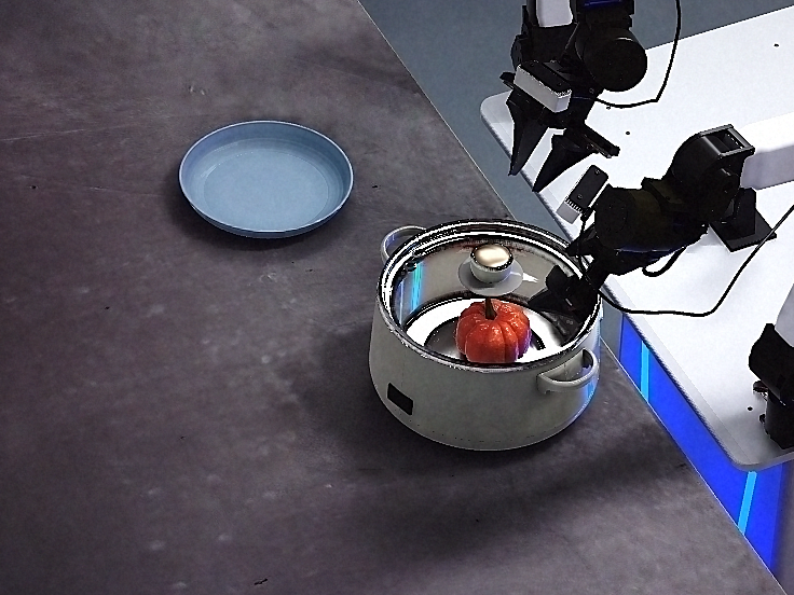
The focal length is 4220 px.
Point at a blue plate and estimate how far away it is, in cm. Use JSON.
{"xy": [281, 195], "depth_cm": 481.1}
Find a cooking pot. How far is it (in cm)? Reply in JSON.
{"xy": [435, 403], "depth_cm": 446.2}
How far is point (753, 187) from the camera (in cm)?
424.6
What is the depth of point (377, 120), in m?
4.929
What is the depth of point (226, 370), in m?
4.595
